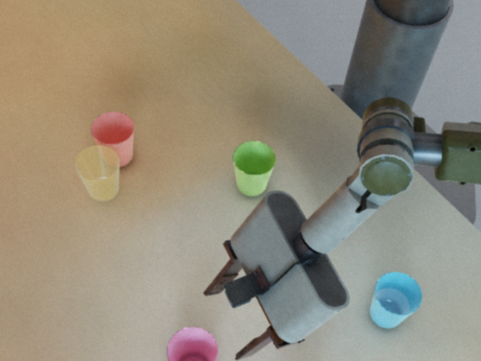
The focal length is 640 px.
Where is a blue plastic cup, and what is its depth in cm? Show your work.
Pixel: (400, 287)
Edges: (370, 315), (415, 280)
Size in pixels = √((415 - 370)² + (315 - 280)²) = 57 px
Physical size ≈ 9.6 cm
Distance = focal length × physical size / size in pixels = 640 × 9.6 / 57 = 107.8 cm
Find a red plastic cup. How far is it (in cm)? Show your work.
Pixel: (115, 124)
Edges: (98, 116), (132, 150)
Size in pixels = √((132 - 98)² + (150 - 116)²) = 48 px
Physical size ≈ 8.4 cm
Distance = focal length × physical size / size in pixels = 640 × 8.4 / 48 = 112.0 cm
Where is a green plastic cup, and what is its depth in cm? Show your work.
Pixel: (255, 173)
Edges: (251, 141), (259, 193)
Size in pixels = √((259 - 251)² + (193 - 141)²) = 53 px
Physical size ≈ 9.6 cm
Distance = focal length × physical size / size in pixels = 640 × 9.6 / 53 = 115.9 cm
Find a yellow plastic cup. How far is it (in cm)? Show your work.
Pixel: (94, 171)
Edges: (97, 145), (97, 200)
Size in pixels = 200 - 145 = 55 px
Physical size ≈ 9.6 cm
Distance = focal length × physical size / size in pixels = 640 × 9.6 / 55 = 111.7 cm
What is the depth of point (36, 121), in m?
1.22
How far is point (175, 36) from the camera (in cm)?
135.7
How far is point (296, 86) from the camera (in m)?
1.31
